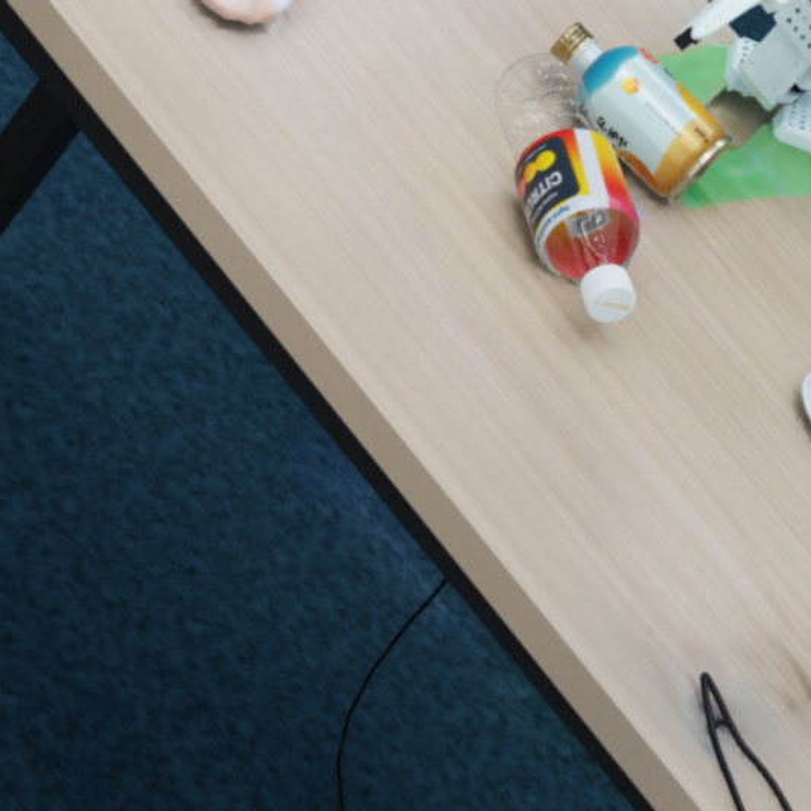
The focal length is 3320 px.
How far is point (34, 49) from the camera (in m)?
2.021
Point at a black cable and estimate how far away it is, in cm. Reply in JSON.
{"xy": [749, 753], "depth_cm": 187.5}
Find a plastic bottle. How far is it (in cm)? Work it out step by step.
Pixel: (542, 133)
Edge pixels: (515, 187), (616, 153)
Size in the image = √((616 − 515)² + (187 − 153)²) = 107 px
Physical size ≈ 6.8 cm
Distance = focal length × physical size ÷ size in the image = 3320 × 6.8 ÷ 107 = 211.0 cm
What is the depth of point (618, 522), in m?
1.959
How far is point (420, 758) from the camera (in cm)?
289.2
